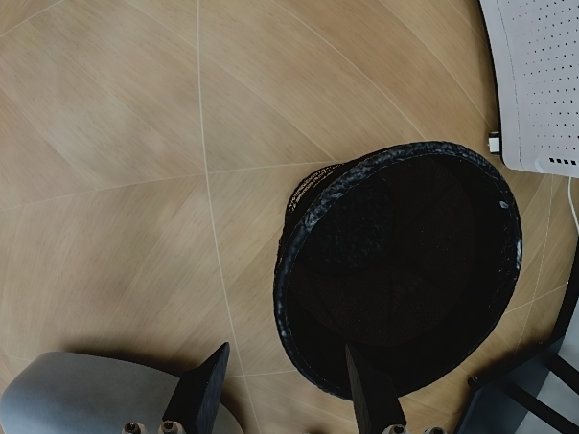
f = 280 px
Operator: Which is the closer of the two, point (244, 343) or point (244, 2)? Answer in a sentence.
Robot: Point (244, 2) is closer.
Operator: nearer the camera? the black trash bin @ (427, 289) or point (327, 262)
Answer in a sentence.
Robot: The black trash bin @ (427, 289) is closer.
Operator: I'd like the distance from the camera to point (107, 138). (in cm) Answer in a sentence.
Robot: The depth is 38.1 cm.
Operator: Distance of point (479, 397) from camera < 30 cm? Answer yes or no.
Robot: No.
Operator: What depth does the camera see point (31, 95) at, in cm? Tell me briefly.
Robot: Estimated at 33.7 cm.
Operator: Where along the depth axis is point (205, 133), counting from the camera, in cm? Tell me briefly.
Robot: Maybe 39.9 cm.
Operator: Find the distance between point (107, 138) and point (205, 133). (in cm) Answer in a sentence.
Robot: They're about 17.2 cm apart.
